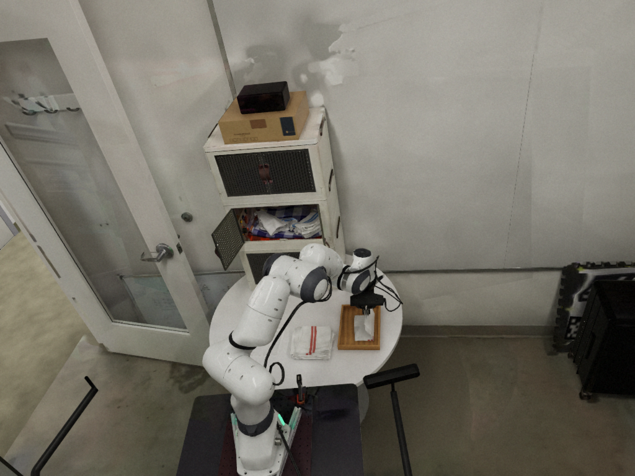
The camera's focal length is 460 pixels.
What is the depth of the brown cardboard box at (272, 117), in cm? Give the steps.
True size ≈ 37.3 cm
Opposite edges: (218, 122), (308, 114)
Size in pixels = sqrt((308 - 218)^2 + (122 - 114)^2) = 90 px
Depth = focal length * true size / size in pixels = 460 * 37.3 / 90 = 190.6 cm
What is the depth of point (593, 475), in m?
2.121
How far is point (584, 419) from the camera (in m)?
2.327
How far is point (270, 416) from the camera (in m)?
1.431
